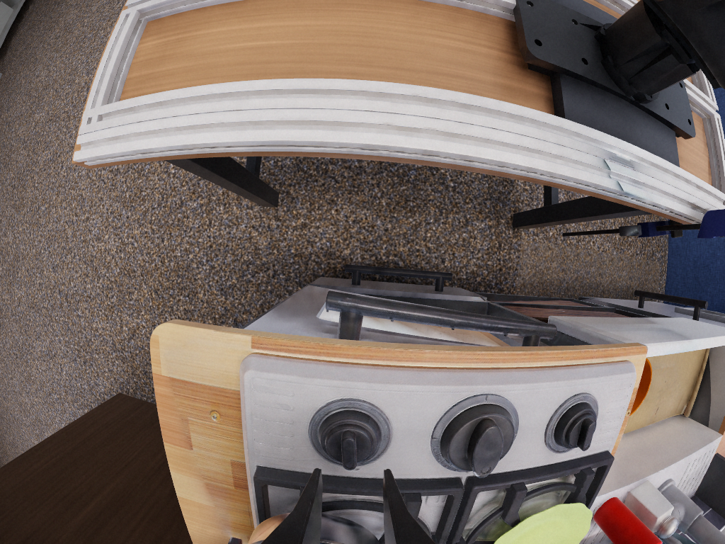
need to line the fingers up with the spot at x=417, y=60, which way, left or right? right
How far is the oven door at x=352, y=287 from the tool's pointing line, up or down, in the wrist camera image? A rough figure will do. About 0.03 meters up.
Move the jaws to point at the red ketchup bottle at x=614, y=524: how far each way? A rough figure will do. 0.25 meters right and 0.15 meters down in the gripper frame.
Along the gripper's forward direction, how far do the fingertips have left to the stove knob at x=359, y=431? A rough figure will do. Approx. 0.03 meters.
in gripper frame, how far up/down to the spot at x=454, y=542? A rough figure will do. The up/down offset of the spot at x=454, y=542 from the tool axis, in gripper coordinates, is 0.11 meters down.
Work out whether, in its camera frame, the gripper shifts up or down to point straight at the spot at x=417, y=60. Shift up.
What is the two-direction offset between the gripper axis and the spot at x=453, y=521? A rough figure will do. Shift 0.07 meters right and 0.08 meters down.
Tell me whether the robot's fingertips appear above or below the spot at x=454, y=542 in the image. In the image, the robot's fingertips are above the spot at x=454, y=542.
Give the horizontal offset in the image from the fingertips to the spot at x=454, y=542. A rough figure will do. Probably 0.07 meters right.
